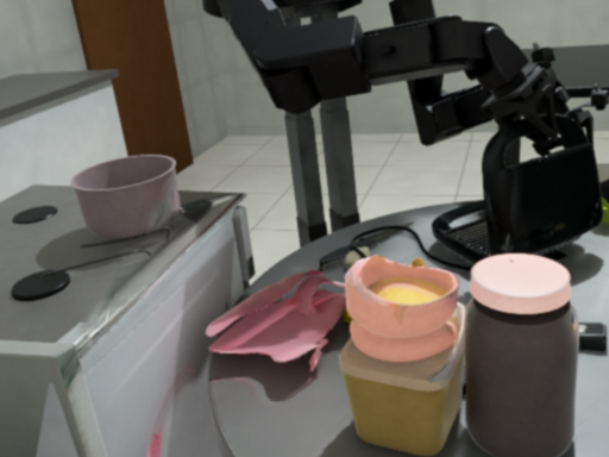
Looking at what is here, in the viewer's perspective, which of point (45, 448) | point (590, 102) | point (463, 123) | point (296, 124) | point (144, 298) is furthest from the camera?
point (296, 124)

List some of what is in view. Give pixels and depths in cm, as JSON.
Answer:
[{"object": "pink saucepan", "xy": [114, 194], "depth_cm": 95.3}, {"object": "mustard-yellow container", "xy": [400, 418], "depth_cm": 72.8}, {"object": "black sandwich grill", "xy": [554, 213], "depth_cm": 103.3}, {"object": "dark jar", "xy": [518, 383], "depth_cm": 66.6}, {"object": "pink bib", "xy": [278, 320], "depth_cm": 100.6}, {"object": "pink bowl", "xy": [388, 312], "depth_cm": 69.7}]

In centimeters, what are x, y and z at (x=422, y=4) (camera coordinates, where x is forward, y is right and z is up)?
(141.1, 26.0, 49.2)

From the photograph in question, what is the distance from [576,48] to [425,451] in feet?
8.27

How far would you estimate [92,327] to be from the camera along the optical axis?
79.6 cm

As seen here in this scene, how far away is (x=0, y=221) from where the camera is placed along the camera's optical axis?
1.15 m

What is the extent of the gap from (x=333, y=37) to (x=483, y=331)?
0.52 m

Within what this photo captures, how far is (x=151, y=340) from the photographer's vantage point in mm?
920

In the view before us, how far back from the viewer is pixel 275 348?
3.019ft

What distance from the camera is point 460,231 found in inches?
45.69

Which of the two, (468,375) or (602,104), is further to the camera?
(602,104)

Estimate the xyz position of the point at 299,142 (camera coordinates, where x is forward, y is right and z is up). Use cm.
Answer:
(156.1, -1.3, 20.6)

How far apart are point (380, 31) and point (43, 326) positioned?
628mm

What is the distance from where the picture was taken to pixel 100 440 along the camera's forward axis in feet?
2.62

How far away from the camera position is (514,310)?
65.2cm

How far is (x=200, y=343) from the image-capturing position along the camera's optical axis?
104.9 centimetres

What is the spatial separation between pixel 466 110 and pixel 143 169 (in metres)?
0.69

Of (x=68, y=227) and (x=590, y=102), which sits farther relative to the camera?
(x=590, y=102)
